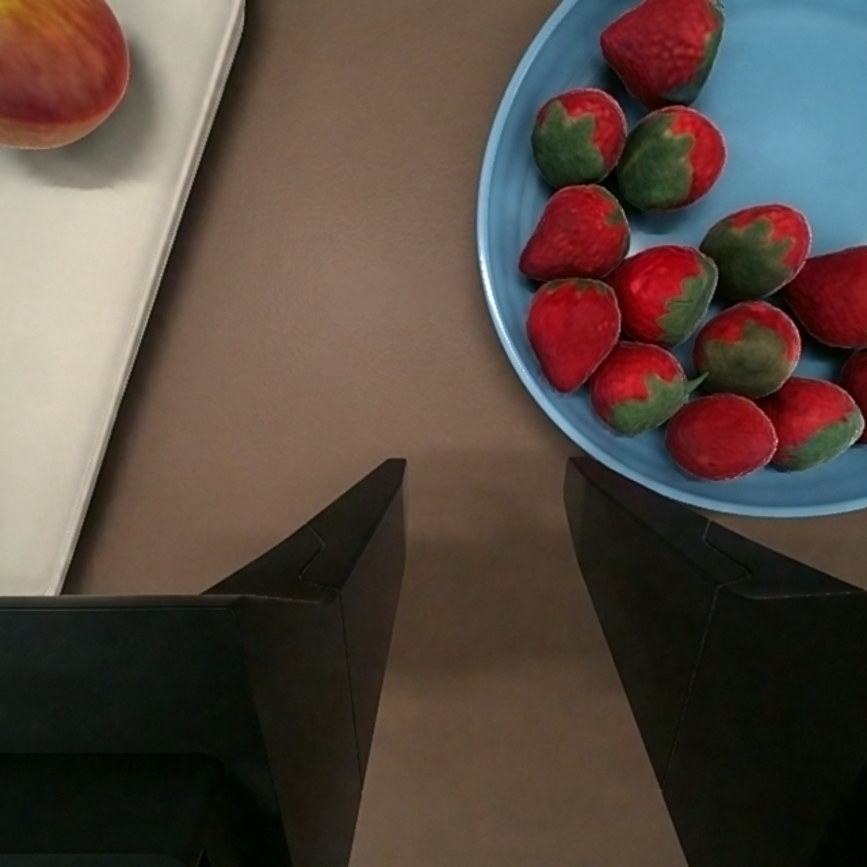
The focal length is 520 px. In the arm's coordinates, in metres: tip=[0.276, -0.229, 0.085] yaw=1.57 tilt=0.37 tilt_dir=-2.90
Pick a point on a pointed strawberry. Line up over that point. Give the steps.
Pointed strawberry: at (599, 233)
Spot straight below the gripper: (486, 437)
Error right in the picture ≈ 0.037 m
Error up in the picture ≈ 0.069 m
Picture right, in the arm's axes = (cos(yaw), sin(yaw)) = (cos(1.57), sin(1.57)) = (0.001, 1.000)
Picture up, in the arm's axes = (-sin(yaw), cos(yaw)) = (-1.000, 0.001)
Move = error right × picture right + error up × picture up = 0.037 × (0.001, 1.000) + 0.069 × (-1.000, 0.001) = (-0.069, 0.037) m
Target = tip + move = (0.276, -0.229) + (-0.069, 0.037) = (0.207, -0.192) m
Length of the move = √((-0.069)² + 0.037²) = 0.078 m
Already lined up (within 0.02 m)? 0.078 ≥ 0.02, so no
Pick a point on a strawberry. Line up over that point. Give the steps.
Strawberry: at (622, 389)
Spot straight below the gripper: (486, 437)
Error right in the picture ≈ 0.045 m
Error up in the picture ≈ 0.019 m
Picture right, in the arm's axes = (cos(yaw), sin(yaw)) = (cos(1.57), sin(1.57)) = (0.001, 1.000)
Picture up, in the arm's axes = (-sin(yaw), cos(yaw)) = (-1.000, 0.001)
Move = error right × picture right + error up × picture up = 0.045 × (0.001, 1.000) + 0.019 × (-1.000, 0.001) = (-0.019, 0.045) m
Target = tip + move = (0.276, -0.229) + (-0.019, 0.045) = (0.257, -0.184) m
Length of the move = √((-0.019)² + 0.045²) = 0.049 m
Already lined up (within 0.02 m)? 0.049 ≥ 0.02, so no
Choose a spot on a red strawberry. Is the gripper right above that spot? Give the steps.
Red strawberry: at (732, 453)
Spot straight below the gripper: (486, 437)
Error right in the picture ≈ 0.077 m
Error up in the picture ≈ -0.002 m
Picture right, in the arm's axes = (cos(yaw), sin(yaw)) = (cos(1.57), sin(1.57)) = (0.001, 1.000)
Picture up, in the arm's axes = (-sin(yaw), cos(yaw)) = (-1.000, 0.001)
Move = error right × picture right + error up × picture up = 0.077 × (0.001, 1.000) + (-0.002) × (-1.000, 0.001) = (0.002, 0.077) m
Target = tip + move = (0.276, -0.229) + (0.002, 0.077) = (0.278, -0.152) m
Length of the move = √(0.002² + 0.077²) = 0.077 m
Lined up (within 0.02 m)? 0.077 ≥ 0.02, so no
